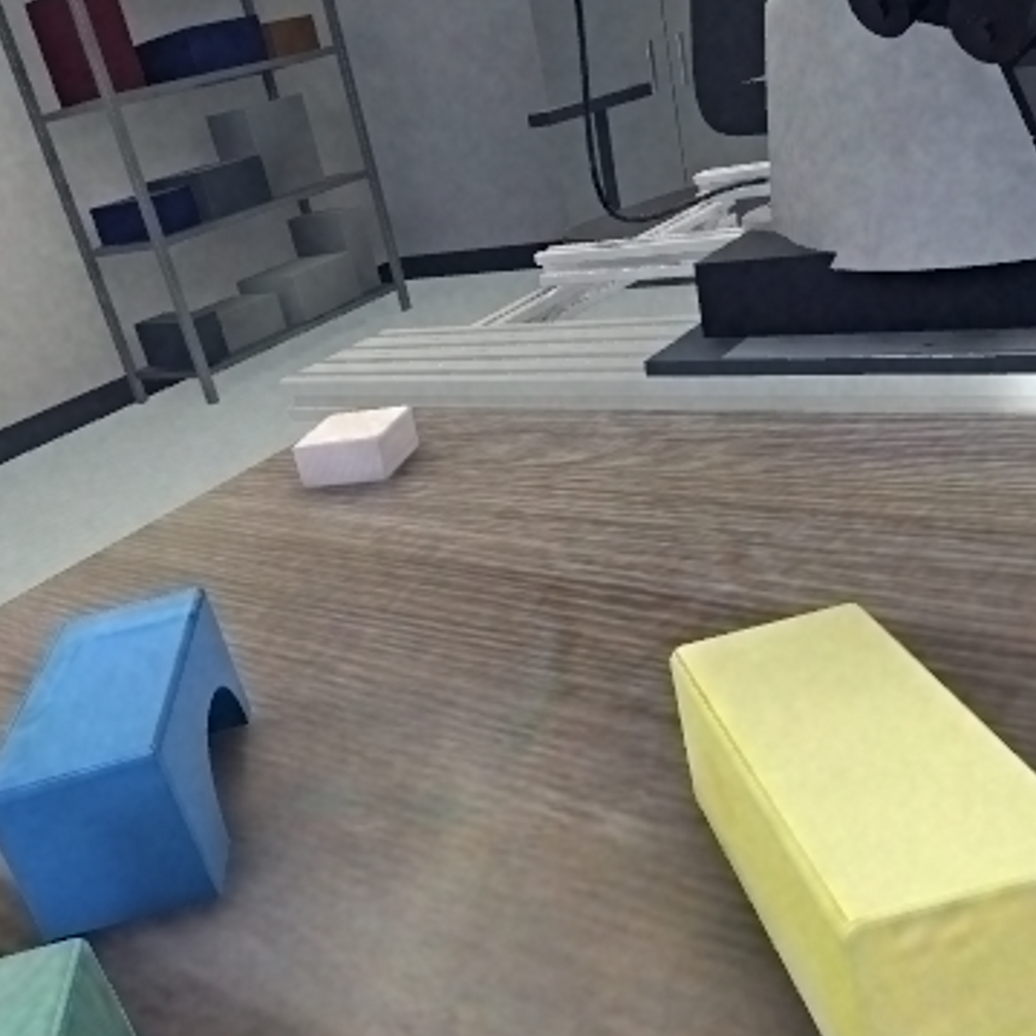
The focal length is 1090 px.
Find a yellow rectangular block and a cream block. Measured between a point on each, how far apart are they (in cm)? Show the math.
Yellow rectangular block: at (878, 898), depth ~ 10.9 cm
Cream block: at (385, 442), depth ~ 34.2 cm
Difference in the image plane ~ 10.1 cm
Depth difference = 34.2 - 10.9 = 23.3 cm
Straight-line distance = sqrt(difference in the image plane**2 + depth difference**2) = sqrt(10.1**2 + 23.3**2) = 25.4 cm
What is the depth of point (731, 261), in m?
0.37
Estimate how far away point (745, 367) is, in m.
0.37
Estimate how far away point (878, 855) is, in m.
0.12
